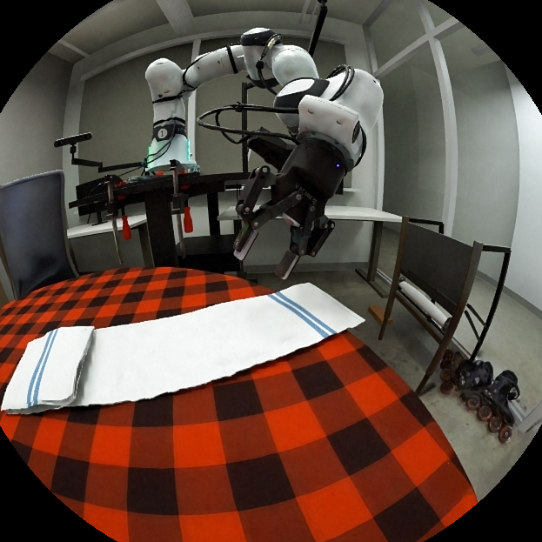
Q: distance the white tea towel seen at (50,357) and the point at (467,256)
Give it in cm. Return JSON.
A: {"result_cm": 110.5}
Q: distance the point at (184,313) and the point at (84,410)
Give it in cm. Return JSON.
A: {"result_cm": 20.0}
Q: distance the point at (257,224) and the point at (426,299)
Give it in cm. Return JSON.
A: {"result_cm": 97.0}
Q: distance the point at (227,309) and the point at (405,249)
Give it in cm. Return JSON.
A: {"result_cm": 105.4}
Q: I need to know which is nearer the camera, the white tea towel seen at (50,357) or the point at (467,256). Return JSON.
A: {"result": "white tea towel seen at (50,357)"}
Q: the camera and the point at (405,249) less than 77 cm apart? Return JSON.
A: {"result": false}
Q: Can you tell if the point at (426,299) is closer to the camera than the point at (257,224)? Return JSON.
A: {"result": false}
